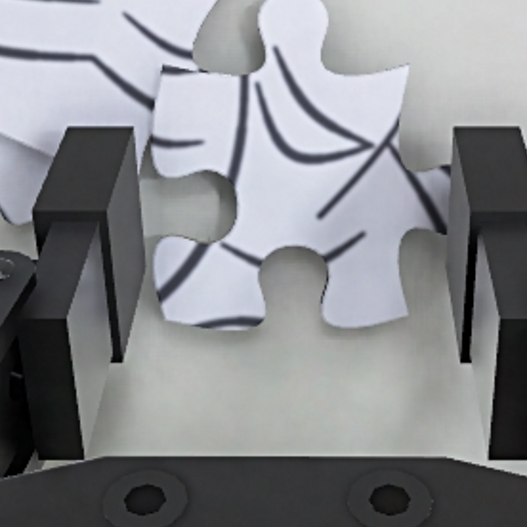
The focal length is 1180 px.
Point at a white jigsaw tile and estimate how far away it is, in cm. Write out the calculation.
Location: (300, 115)
Edges: (152, 162), (400, 158)
Size in pixels = √((400 − 152)² + (162 − 158)²) = 248 px
True size ≈ 2.8 cm
Depth = focal length × true size ÷ size in pixels = 1180 × 2.8 ÷ 248 = 13.3 cm
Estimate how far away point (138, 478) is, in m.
0.074
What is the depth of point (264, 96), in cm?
13.2
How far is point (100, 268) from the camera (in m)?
0.109
